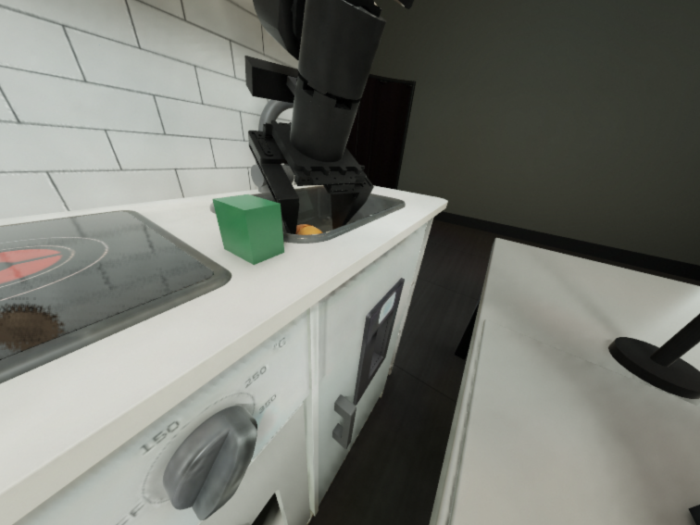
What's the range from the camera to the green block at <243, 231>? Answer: 136mm.
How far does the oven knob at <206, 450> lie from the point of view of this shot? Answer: 94mm.
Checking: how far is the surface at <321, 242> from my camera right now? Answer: 188mm.
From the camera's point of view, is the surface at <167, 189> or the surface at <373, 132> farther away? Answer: The surface at <373, 132>.
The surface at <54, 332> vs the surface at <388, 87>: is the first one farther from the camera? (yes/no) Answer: No.
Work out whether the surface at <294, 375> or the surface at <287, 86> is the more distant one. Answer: The surface at <287, 86>.
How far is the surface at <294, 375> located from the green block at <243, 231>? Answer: 114mm.
